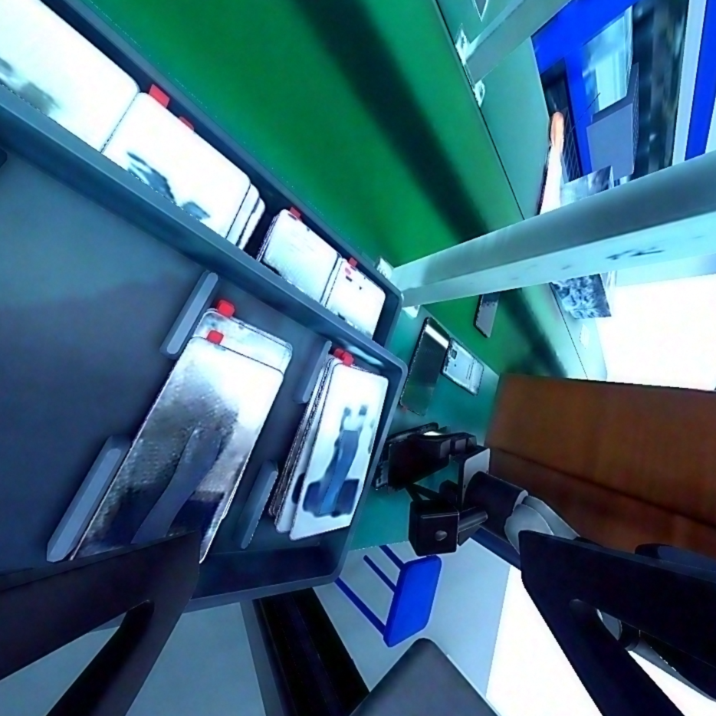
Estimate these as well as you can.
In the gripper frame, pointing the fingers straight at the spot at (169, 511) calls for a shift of 13.0 cm to the left and 3.9 cm down.
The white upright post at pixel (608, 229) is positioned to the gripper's right.
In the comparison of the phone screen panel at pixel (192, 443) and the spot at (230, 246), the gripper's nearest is the phone screen panel at pixel (192, 443).
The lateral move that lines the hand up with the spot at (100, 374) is 16.0 cm to the left.
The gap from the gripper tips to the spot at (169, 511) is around 16.9 cm.
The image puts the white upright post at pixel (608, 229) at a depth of 16.1 cm.
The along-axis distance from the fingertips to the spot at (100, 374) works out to 7.3 cm.
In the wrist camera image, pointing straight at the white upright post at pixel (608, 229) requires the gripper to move up.
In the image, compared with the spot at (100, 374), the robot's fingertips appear lower.
